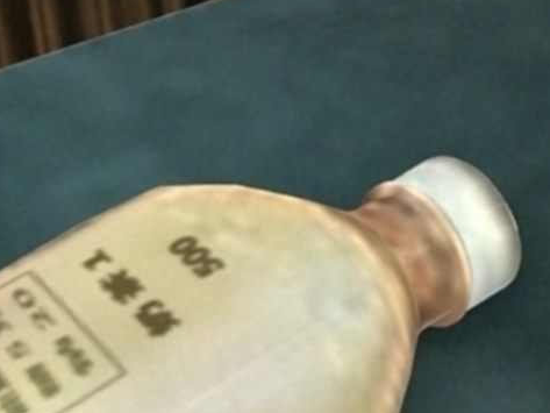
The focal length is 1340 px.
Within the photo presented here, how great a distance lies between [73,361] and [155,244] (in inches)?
1.12

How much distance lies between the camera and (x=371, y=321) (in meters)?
0.225

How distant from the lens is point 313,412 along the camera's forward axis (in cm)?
21.8

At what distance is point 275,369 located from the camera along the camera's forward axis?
211 millimetres

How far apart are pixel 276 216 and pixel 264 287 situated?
0.022 m

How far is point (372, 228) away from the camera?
0.818 feet

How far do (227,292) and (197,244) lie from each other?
0.014m

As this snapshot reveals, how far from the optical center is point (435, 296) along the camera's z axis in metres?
0.254

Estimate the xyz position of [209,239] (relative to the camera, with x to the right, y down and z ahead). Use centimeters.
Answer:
(-1.1, 0.5, 22.9)

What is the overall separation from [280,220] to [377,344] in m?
0.028

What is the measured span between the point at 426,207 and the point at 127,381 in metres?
0.076

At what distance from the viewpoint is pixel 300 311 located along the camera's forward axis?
215 millimetres

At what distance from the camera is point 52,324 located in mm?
216

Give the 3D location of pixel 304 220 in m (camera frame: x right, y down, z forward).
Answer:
(0.005, 0.002, 0.237)

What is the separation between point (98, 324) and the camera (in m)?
0.215

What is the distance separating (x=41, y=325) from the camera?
0.216 meters

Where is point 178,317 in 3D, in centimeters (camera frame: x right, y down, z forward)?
(-1.5, 1.7, 21.4)
